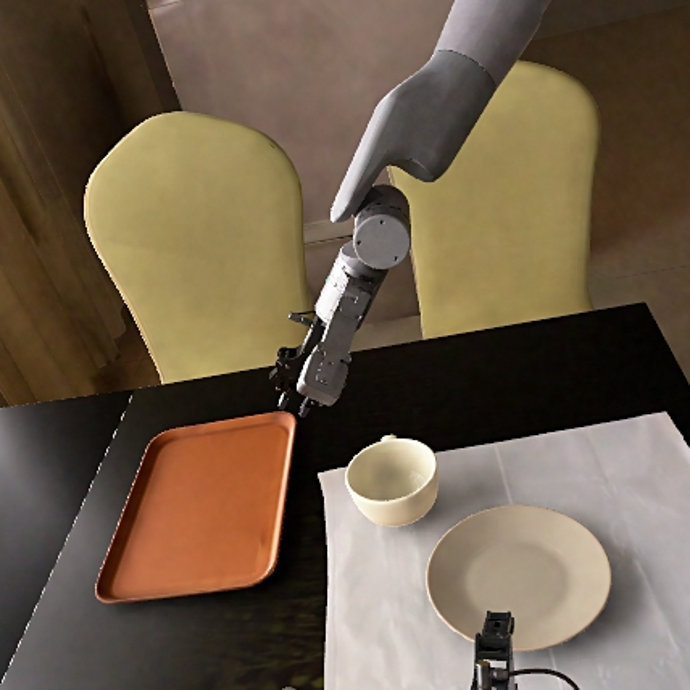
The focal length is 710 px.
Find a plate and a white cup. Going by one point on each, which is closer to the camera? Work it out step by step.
Plate: pixel (511, 544), depth ≈ 73.7 cm
White cup: pixel (384, 487), depth ≈ 83.2 cm
Compare the depths: 73.7 < 83.2
Closer: plate
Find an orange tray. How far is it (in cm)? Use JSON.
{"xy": [226, 490], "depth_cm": 91.7}
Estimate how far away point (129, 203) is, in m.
1.47
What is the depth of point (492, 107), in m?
1.43
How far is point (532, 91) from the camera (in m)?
1.40
